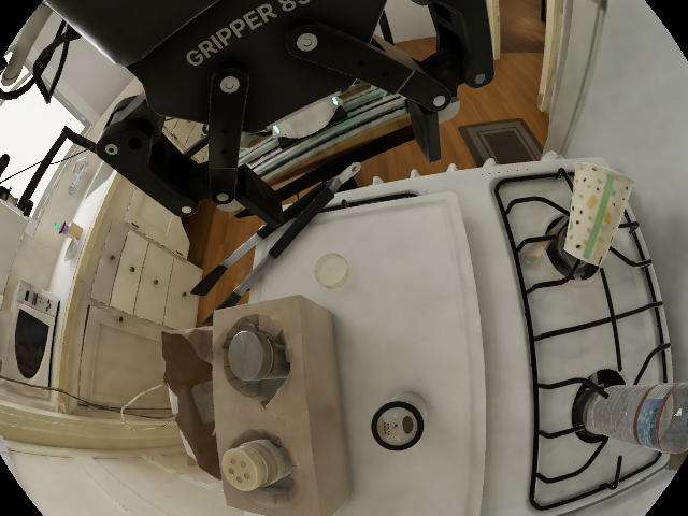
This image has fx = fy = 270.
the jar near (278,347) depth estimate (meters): 0.23
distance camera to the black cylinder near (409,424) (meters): 0.16
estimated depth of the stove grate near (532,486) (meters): 0.18
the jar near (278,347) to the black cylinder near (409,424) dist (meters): 0.13
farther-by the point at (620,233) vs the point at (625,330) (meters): 0.04
